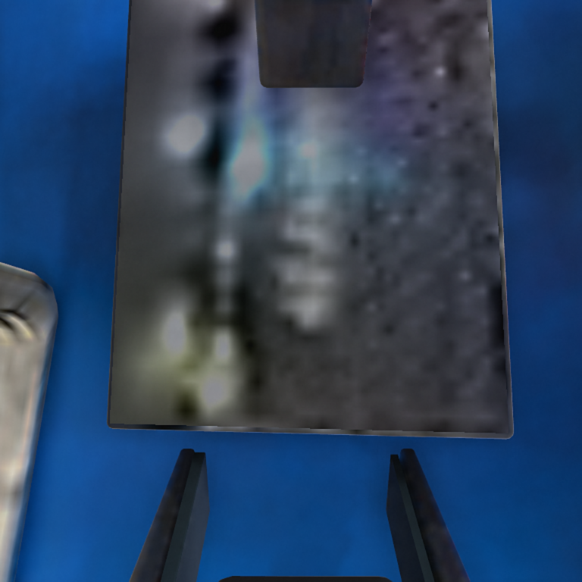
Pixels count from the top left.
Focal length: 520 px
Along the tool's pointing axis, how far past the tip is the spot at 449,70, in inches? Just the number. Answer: 1.1
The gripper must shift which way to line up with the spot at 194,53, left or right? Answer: left
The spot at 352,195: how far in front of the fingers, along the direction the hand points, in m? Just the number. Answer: 0.014
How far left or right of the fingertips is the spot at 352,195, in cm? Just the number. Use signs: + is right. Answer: 1.4
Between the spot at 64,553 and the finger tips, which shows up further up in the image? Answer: the finger tips
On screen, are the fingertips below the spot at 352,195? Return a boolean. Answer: true
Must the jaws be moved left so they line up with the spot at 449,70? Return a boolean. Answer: false
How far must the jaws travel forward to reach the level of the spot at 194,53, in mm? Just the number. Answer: 41
